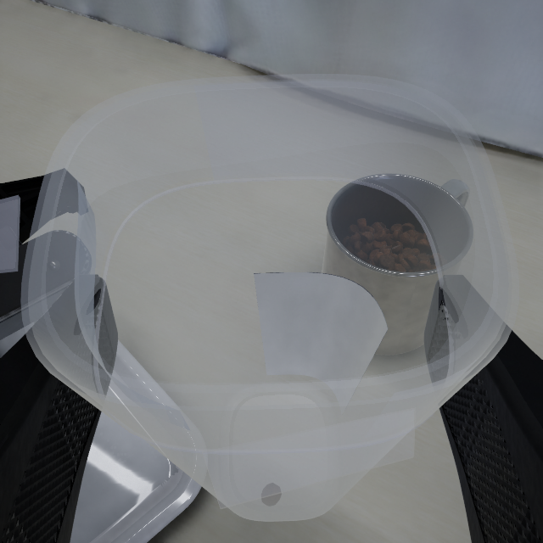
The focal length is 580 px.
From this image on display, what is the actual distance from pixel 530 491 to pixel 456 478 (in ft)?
0.79

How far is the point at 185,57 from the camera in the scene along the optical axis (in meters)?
0.59

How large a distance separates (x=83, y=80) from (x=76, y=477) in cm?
51.8

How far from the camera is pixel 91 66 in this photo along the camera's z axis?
0.58 metres

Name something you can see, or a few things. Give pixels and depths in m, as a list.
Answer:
- clear container (305, 306): 0.200 m

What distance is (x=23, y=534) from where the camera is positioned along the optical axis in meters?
0.09

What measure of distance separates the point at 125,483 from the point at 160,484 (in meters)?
0.02

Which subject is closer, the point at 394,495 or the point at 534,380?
the point at 534,380

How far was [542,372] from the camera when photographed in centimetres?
10.1

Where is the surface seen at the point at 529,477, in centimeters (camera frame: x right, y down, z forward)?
(3.9, 3.1, 8.7)

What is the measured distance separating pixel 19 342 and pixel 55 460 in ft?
0.07

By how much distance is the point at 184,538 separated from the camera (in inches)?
11.31

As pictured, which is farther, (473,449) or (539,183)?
(539,183)

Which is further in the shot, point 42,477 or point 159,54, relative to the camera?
point 159,54

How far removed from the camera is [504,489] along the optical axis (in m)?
0.10

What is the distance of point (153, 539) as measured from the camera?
0.942ft

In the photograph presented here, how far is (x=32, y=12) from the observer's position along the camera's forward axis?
65.1 centimetres

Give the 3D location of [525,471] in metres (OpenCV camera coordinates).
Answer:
(0.039, 0.031, 0.089)
